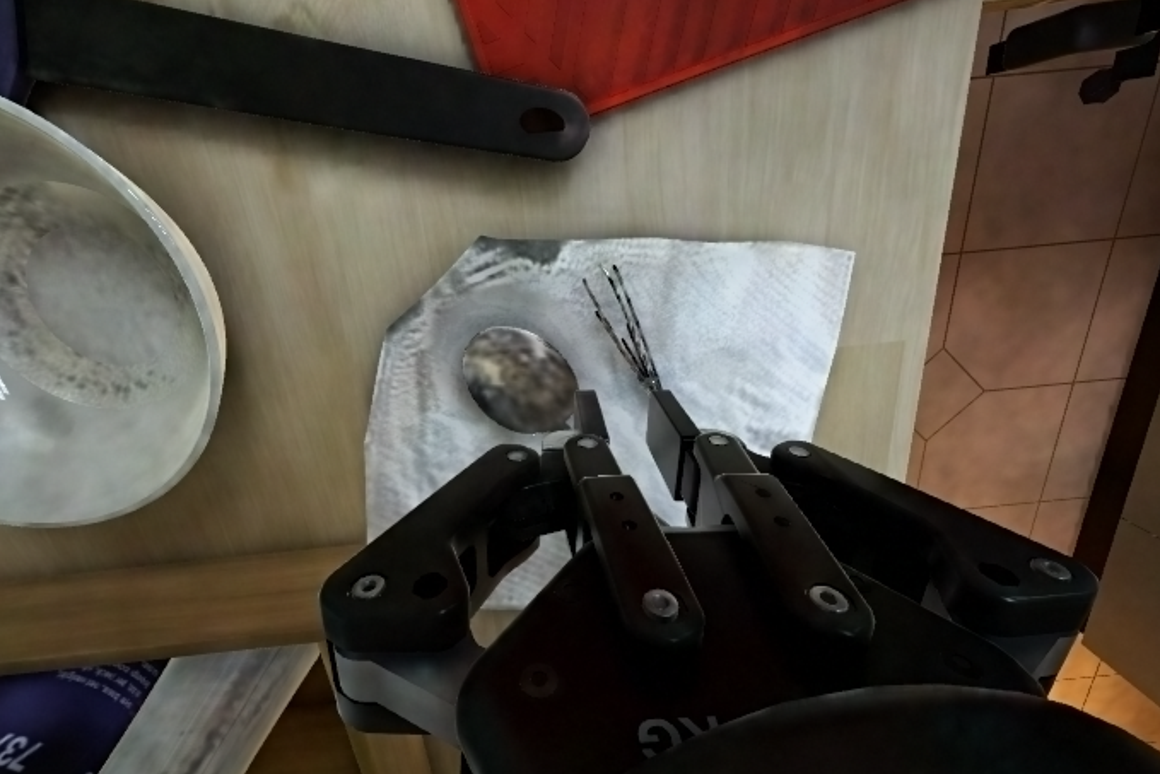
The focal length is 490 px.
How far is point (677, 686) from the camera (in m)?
0.066
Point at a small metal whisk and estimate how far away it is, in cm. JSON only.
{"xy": [646, 383], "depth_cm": 20.9}
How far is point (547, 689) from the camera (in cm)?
6.5
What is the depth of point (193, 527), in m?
0.237
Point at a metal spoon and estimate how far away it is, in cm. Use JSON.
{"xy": [501, 359], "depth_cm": 20.0}
